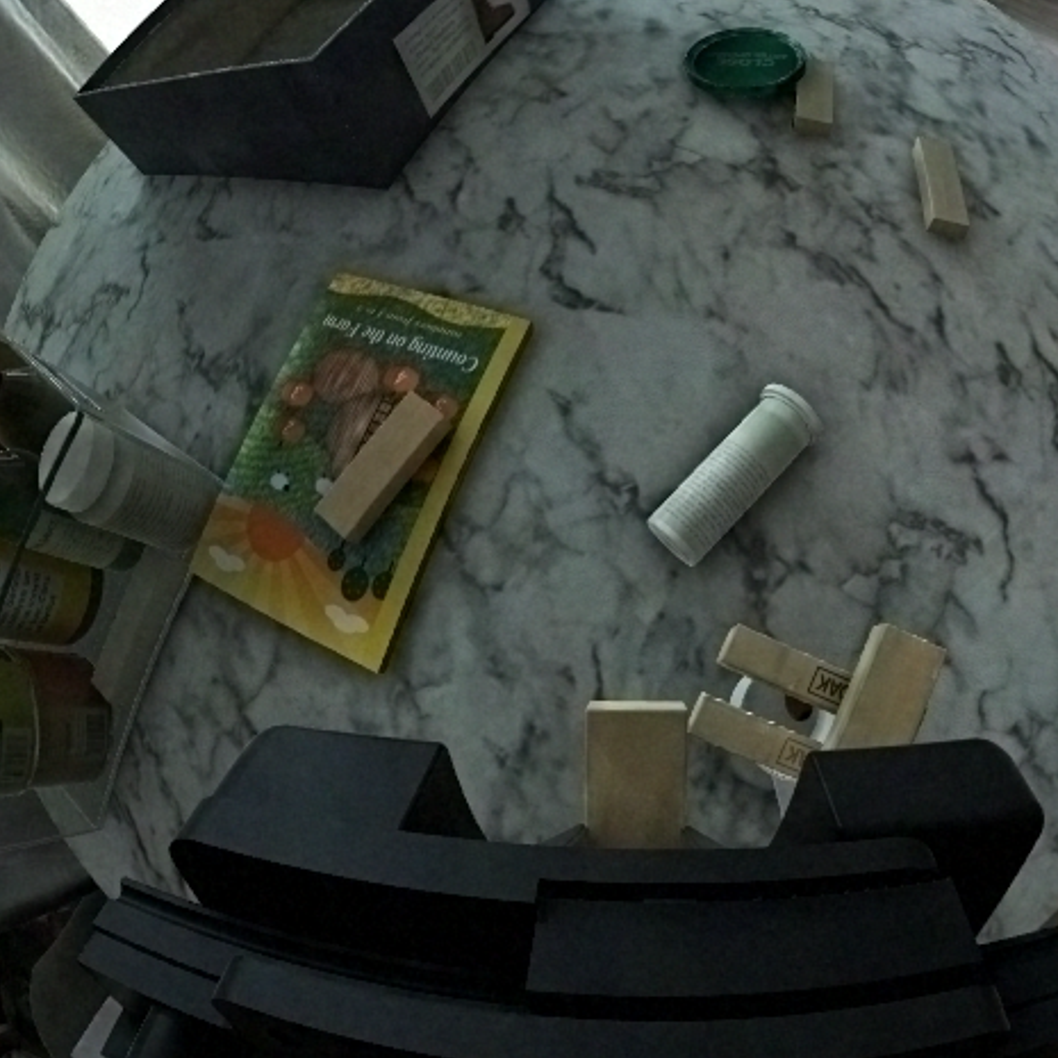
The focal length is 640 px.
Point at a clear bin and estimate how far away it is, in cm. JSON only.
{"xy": [71, 626], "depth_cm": 22.1}
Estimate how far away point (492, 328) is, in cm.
31.3
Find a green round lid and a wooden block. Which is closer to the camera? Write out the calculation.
Green round lid: pixel (756, 73), depth ~ 34.4 cm
Wooden block: pixel (629, 740), depth ~ 14.6 cm
Depths: 14.6 < 34.4
Closer: wooden block
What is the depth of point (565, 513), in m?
0.298
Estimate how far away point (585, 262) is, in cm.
32.9
